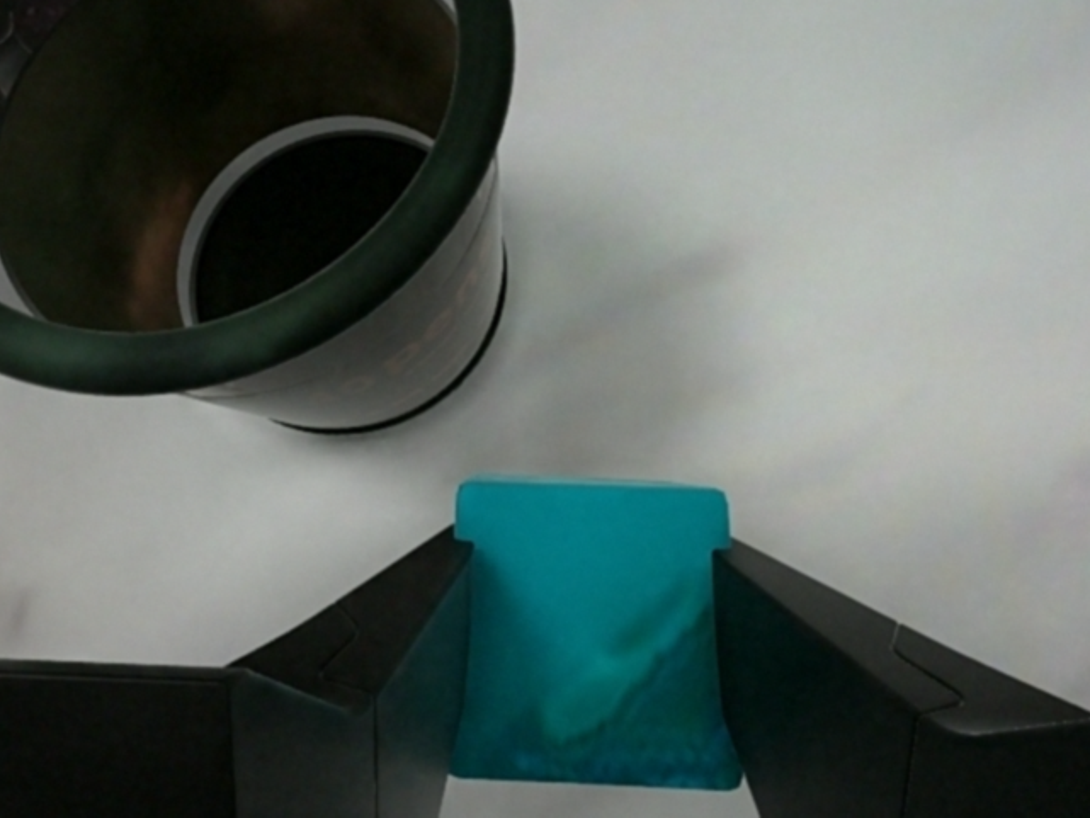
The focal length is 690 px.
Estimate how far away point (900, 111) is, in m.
0.192
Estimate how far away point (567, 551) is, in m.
0.094
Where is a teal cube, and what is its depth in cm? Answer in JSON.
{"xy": [580, 669], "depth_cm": 9.0}
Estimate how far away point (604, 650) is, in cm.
9.1
